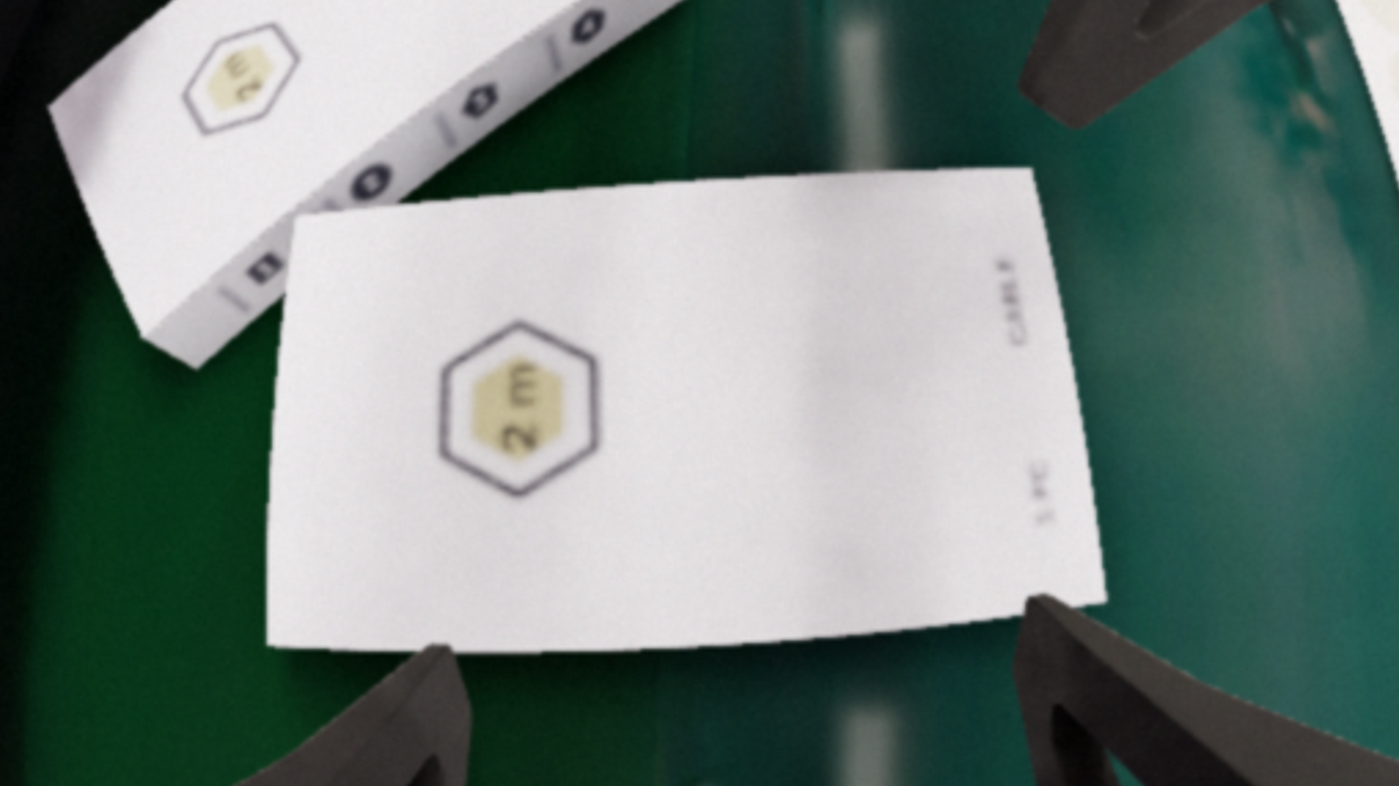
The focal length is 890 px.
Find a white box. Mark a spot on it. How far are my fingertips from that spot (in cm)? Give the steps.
Where the fingertips would meet: pixel (740, 664), depth ≈ 10.9 cm
White box: pixel (650, 394), depth ≈ 19.6 cm
Forward = object depth - fingertip depth = 19.6 - 10.9 = 8.7 cm
Right of the fingertips ≈ -1.9 cm
Down from the fingertips ≈ -2.9 cm
Straight-line distance = √(forward² + right² + down²) = √(8.7² + (-1.9)² + (-2.9)²) = 9.4 cm
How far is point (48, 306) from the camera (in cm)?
23.7
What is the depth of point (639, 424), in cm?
19.4
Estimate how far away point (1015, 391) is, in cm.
19.5
